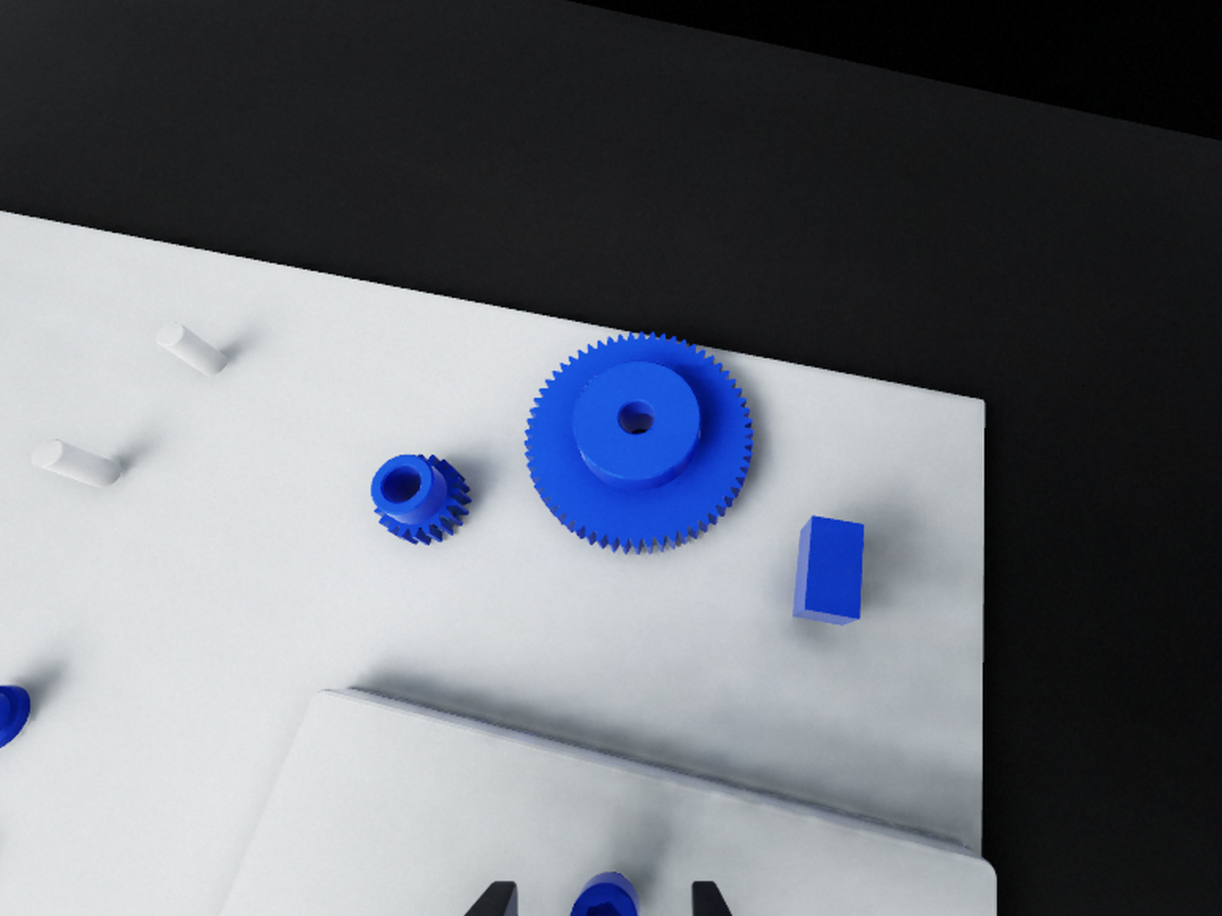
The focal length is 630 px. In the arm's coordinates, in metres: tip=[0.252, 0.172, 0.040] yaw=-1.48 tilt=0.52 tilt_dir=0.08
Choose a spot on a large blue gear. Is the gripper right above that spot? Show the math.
Large blue gear: pixel (614, 509)
Going straight down, the gripper lands at: (607, 901)
Error right in the image ≈ -0.003 m
Error up in the image ≈ 0.076 m
Image right, in the arm's axes = (cos(yaw), sin(yaw)) = (cos(-1.48), sin(-1.48)) = (0.091, -0.996)
Image up, in the arm's axes = (-sin(yaw), cos(yaw)) = (0.996, 0.091)
Move = error right × image right + error up × image up = -0.003 × (0.091, -0.996) + 0.076 × (0.996, 0.091) = (0.075, 0.010) m
New position = tip + move = (0.252, 0.172) + (0.075, 0.010) = (0.327, 0.182) m
Distance to move = √(0.075² + 0.010²) = 0.076 m
Lined up (within 0.02 m)? 0.076 ≥ 0.02, so no
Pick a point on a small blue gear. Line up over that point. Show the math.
Small blue gear: pixel (406, 511)
Going straight down, the gripper lands at: (607, 901)
Error right in the image ≈ -0.053 m
Error up in the image ≈ 0.072 m
Image right, in the arm's axes = (cos(yaw), sin(yaw)) = (cos(-1.48), sin(-1.48)) = (0.091, -0.996)
Image up, in the arm's axes = (-sin(yaw), cos(yaw)) = (0.996, 0.091)
Move = error right × image right + error up × image up = -0.053 × (0.091, -0.996) + 0.072 × (0.996, 0.091) = (0.067, 0.059) m
New position = tip + move = (0.252, 0.172) + (0.067, 0.059) = (0.319, 0.231) m
Distance to move = √(0.067² + 0.059²) = 0.089 m
Lined up to begin with (within 0.02 m)? 0.089 ≥ 0.02, so no
